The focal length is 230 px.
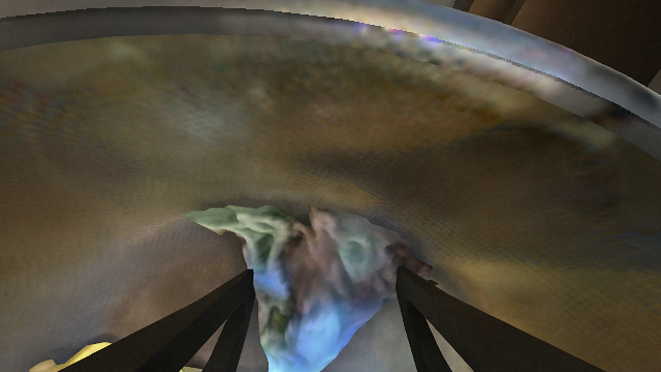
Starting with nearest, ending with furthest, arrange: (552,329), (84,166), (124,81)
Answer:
(124,81), (84,166), (552,329)

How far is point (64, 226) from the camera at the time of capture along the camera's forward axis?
79 millimetres

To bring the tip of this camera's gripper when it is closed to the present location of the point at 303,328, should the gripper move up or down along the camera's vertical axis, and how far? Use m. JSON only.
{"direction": "down", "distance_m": 0.022}

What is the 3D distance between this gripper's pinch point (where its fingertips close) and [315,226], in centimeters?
2.7

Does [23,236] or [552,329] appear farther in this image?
[552,329]

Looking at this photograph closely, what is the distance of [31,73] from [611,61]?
73.3 cm

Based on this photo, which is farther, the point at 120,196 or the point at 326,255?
the point at 326,255

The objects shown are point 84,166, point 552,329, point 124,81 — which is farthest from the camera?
point 552,329

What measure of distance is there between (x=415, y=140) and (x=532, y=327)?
0.119 meters

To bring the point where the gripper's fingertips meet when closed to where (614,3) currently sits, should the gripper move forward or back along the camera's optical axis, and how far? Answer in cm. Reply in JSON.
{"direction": "forward", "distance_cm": 29.8}

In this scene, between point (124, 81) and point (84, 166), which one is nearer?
point (124, 81)

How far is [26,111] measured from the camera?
4.3 centimetres

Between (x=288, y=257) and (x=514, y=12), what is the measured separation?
58.8 cm

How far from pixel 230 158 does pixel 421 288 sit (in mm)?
79

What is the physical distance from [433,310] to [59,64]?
0.343 feet

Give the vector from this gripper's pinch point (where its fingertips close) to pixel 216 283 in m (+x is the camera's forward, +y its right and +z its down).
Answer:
(0.013, -0.060, 0.008)

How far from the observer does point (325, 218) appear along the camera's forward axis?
0.297 ft

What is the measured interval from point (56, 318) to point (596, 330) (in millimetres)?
230

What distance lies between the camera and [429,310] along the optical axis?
0.077 m

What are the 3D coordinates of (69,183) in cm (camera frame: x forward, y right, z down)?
(6.5, -7.5, -0.1)

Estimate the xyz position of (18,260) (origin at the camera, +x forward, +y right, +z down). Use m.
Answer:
(0.080, -0.110, 0.026)

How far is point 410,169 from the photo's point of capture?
0.228ft

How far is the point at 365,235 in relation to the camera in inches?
3.96

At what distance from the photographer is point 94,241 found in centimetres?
9.0

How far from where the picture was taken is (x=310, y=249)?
0.112 metres

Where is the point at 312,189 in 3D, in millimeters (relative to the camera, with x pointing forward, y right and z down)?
(91, -7, 1)

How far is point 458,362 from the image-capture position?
0.139 meters
